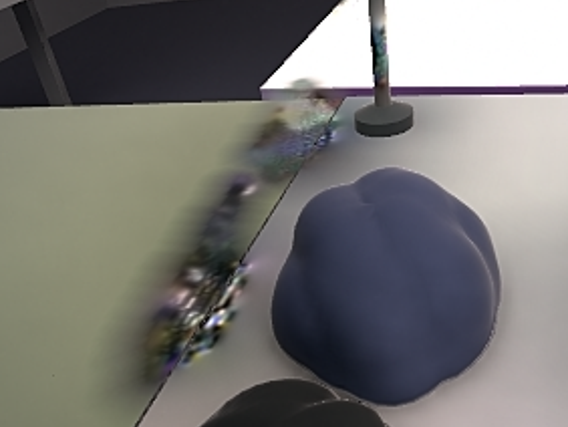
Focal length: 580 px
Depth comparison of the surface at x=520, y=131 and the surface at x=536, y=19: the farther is the surface at x=536, y=19.
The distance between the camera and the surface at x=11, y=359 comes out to 38.4 centimeters.
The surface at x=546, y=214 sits 42.9 centimeters from the camera.
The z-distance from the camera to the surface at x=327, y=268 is 31.1 centimeters.
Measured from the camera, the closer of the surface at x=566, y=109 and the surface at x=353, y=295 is the surface at x=353, y=295.
